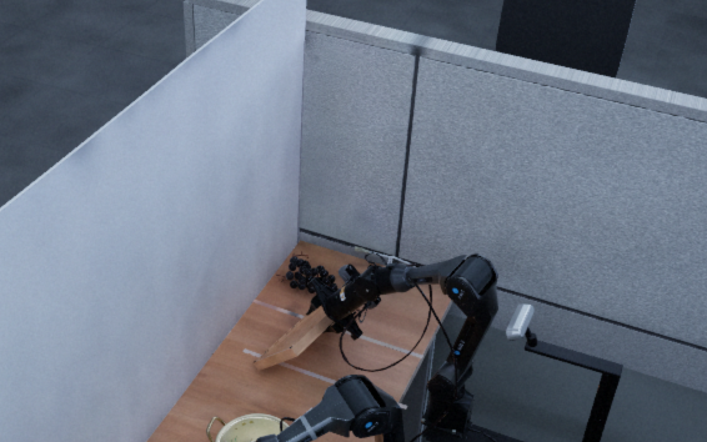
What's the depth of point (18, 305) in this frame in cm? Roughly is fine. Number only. 146
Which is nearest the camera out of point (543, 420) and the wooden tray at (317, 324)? wooden tray at (317, 324)
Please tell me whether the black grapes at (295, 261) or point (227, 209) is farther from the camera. black grapes at (295, 261)
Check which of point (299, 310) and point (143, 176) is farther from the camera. point (299, 310)
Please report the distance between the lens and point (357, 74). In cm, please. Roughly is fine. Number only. 224
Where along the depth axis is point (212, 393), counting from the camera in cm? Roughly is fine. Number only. 215
